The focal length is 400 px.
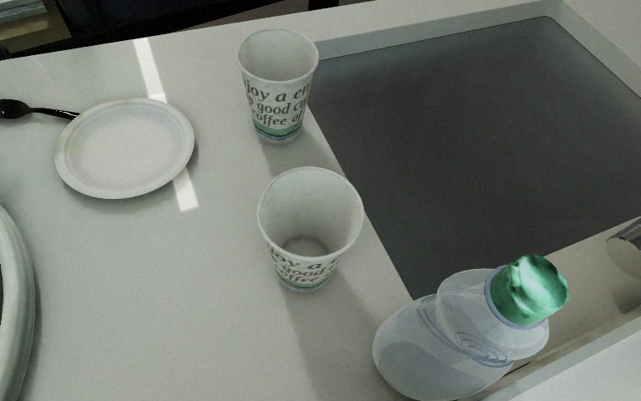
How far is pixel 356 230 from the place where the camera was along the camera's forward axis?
32.6cm

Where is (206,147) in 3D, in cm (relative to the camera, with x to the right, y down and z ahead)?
(-13.9, -6.5, 49.5)

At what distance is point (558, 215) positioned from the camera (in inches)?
21.19

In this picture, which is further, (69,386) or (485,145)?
(485,145)

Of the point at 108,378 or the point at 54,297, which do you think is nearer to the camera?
the point at 108,378

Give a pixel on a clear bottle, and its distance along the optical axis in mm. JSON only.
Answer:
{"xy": [491, 319], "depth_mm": 207}

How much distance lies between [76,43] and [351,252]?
744mm

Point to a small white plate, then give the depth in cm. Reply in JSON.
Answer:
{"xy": [155, 129], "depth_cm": 50.1}

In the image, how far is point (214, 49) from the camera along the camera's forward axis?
23.33 inches

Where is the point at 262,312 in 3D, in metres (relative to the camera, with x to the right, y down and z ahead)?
(-0.056, 0.109, 0.394)

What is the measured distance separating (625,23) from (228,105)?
2.407ft

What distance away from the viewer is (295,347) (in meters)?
0.379

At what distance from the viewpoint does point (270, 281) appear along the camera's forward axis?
0.412 metres

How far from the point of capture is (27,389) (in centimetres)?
34.0

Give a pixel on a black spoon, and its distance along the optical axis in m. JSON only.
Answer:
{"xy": [14, 112], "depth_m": 0.495}

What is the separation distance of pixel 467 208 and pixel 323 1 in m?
1.146

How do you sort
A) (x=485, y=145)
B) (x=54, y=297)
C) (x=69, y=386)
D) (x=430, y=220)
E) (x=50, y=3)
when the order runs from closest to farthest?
(x=69, y=386) < (x=54, y=297) < (x=430, y=220) < (x=485, y=145) < (x=50, y=3)

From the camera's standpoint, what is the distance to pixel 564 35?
30.15 inches

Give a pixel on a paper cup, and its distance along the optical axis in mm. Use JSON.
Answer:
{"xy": [269, 72], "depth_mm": 490}

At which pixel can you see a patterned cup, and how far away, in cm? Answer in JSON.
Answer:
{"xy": [329, 215], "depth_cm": 39.2}

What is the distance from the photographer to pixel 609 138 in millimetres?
627

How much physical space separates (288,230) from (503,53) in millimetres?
553
